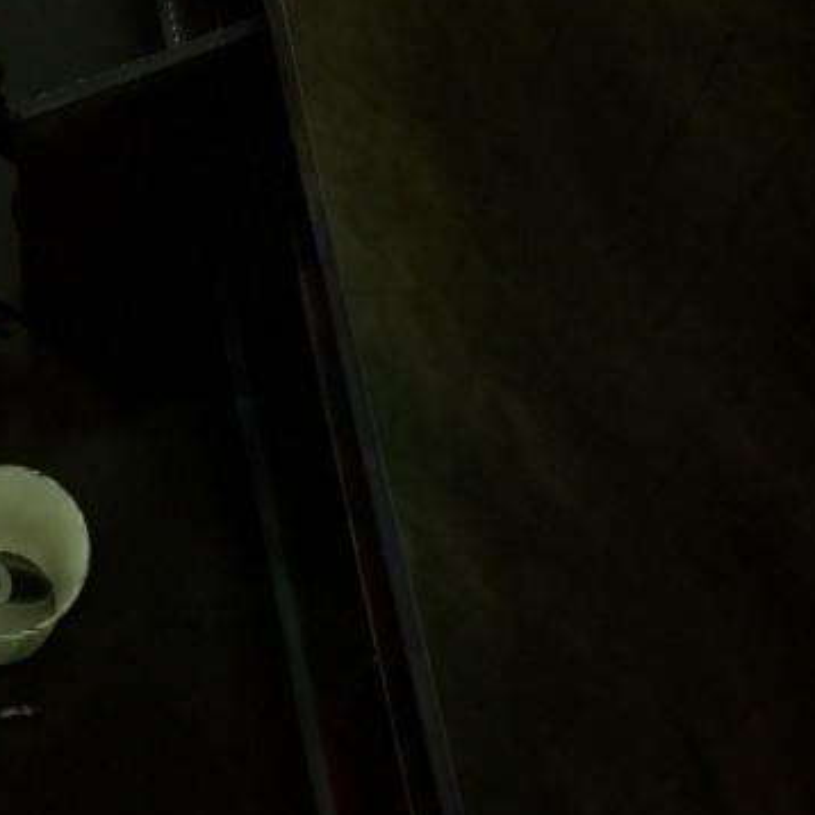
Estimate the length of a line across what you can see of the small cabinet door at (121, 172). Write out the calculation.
True size ~ 13.9 cm
Edge pixels: (11, 214), (263, 120)
Apparent size = sqrt((263 - 11)**2 + (214 - 120)**2) = 269 px
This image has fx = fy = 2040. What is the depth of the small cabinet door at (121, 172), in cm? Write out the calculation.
Distance = focal length * true size / apparent size = 2040 * 13.9 / 269 = 105.4 cm
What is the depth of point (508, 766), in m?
0.802
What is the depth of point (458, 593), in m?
0.830
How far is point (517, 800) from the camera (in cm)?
79.6
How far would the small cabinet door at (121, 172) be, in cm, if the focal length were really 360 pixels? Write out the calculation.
Distance = focal length * true size / apparent size = 360 * 13.9 / 269 = 18.6 cm
